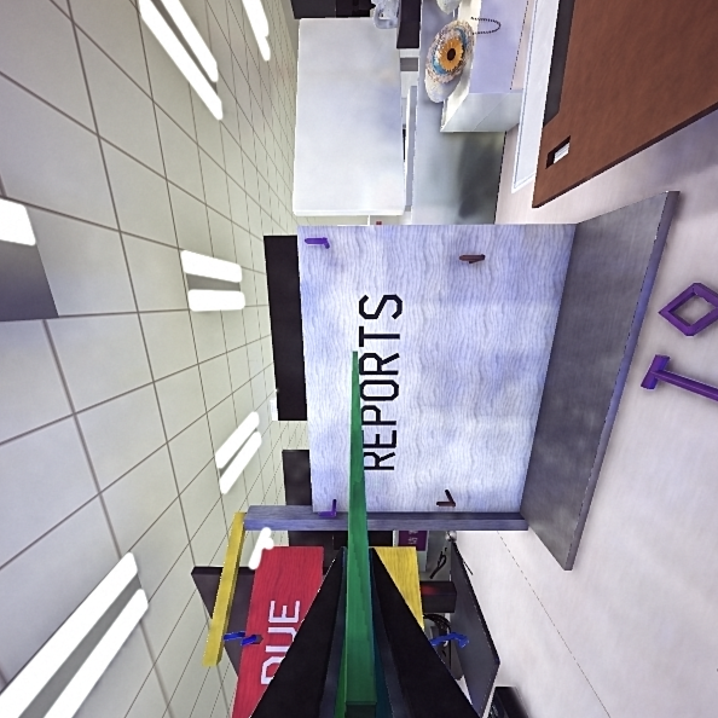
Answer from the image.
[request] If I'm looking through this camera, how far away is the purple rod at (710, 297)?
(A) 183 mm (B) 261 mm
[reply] A
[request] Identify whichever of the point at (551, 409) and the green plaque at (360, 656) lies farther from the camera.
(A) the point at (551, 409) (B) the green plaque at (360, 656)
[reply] A
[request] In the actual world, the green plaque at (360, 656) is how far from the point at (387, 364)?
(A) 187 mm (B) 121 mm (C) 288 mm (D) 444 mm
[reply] C
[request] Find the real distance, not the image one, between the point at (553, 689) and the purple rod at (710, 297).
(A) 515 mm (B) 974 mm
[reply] A
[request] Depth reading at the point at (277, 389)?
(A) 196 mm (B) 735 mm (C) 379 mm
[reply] B
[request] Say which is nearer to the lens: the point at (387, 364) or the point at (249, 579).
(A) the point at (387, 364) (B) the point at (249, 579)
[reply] A
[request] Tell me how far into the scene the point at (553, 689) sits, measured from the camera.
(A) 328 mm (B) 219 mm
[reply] A
